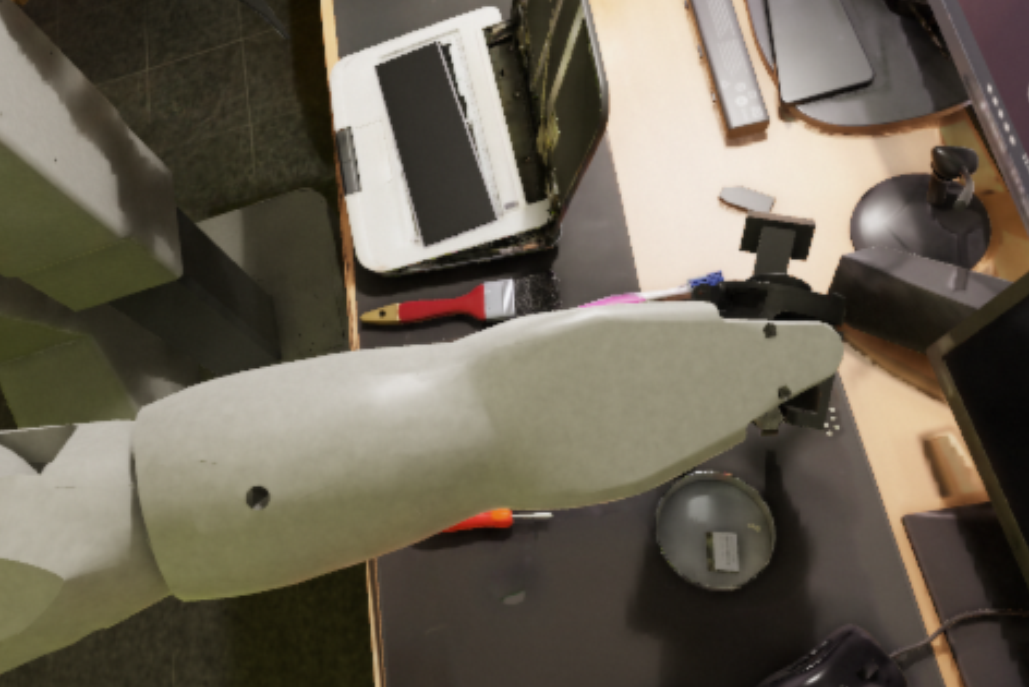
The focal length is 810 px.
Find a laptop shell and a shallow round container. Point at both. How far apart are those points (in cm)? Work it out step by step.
Laptop shell: pixel (537, 92), depth ≈ 78.9 cm
Shallow round container: pixel (689, 504), depth ≈ 66.0 cm
Difference across the image ≈ 38.9 cm
Depth difference = 78.9 - 66.0 = 12.9 cm
Distance = sqrt(difference across the image^2 + depth difference^2) = sqrt(38.9^2 + 12.9^2) = 41.0 cm
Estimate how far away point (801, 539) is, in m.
0.633
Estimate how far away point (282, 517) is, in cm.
35.0
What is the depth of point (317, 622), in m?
1.422
